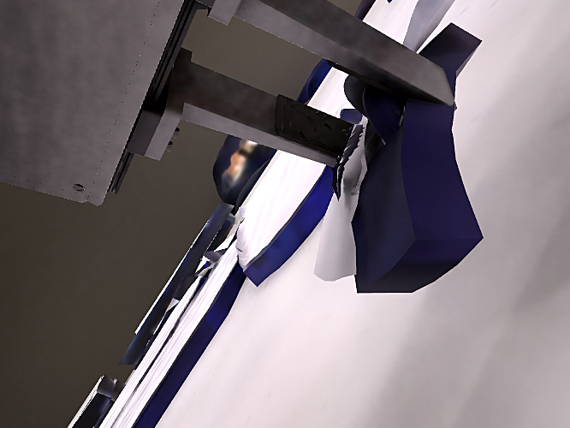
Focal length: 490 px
Q1. Work out whether pixel <163, 43> or pixel <170, 133> is the more distant one.
A1. Pixel <170, 133>.

Q2. Calculate the distance from pixel <448, 178> to pixel <163, 43>. Report lengths in inches. A rough figure will do. Write numbers in words.
A2. Four inches.

Q3. Check: pixel <260, 133> nearer than 6 inches to camera? Write 1 for yes and 0 for no.
A3. 0

